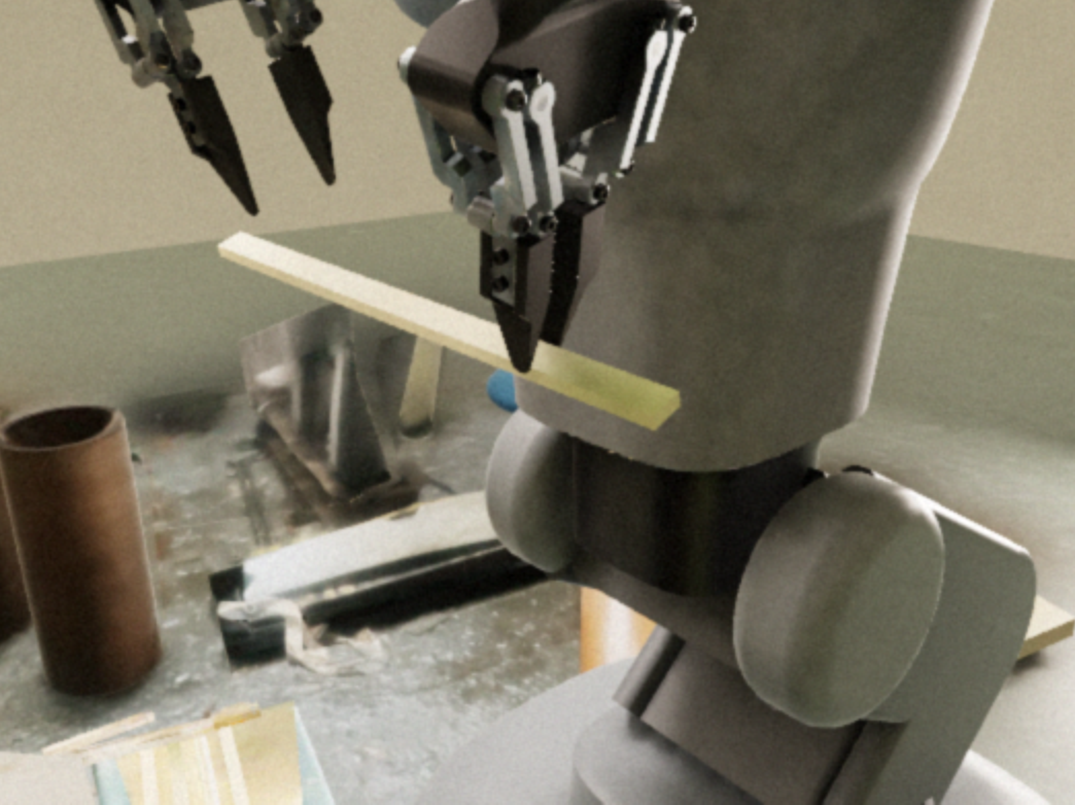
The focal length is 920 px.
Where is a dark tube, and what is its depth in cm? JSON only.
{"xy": [99, 589], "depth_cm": 134.9}
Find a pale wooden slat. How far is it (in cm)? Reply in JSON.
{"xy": [336, 285], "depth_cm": 39.8}
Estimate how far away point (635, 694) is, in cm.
76.7
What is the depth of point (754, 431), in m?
0.472
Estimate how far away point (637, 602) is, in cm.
61.9
